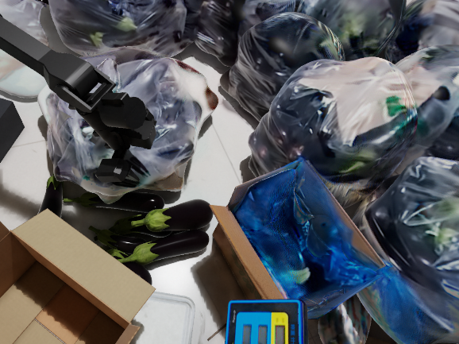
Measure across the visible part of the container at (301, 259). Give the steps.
Real size ≈ 30.9 cm
Opposite edges: (249, 180), (334, 309)
Apparent size = √((334 − 249)² + (309 − 180)²) = 154 px
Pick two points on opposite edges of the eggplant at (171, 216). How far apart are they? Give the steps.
Real size ≈ 6.3 cm
Opposite edges: (169, 207), (175, 230)
Apparent size = √((175 − 169)² + (230 − 207)²) = 24 px
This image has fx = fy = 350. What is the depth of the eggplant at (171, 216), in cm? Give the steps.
Depth = focal length × real size / apparent size = 350 × 6.3 / 24 = 91.9 cm
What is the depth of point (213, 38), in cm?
128.8
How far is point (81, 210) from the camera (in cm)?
100.2
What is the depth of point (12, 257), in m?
0.717
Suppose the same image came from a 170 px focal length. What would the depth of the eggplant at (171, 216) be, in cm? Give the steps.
Depth = focal length × real size / apparent size = 170 × 6.3 / 24 = 44.6 cm
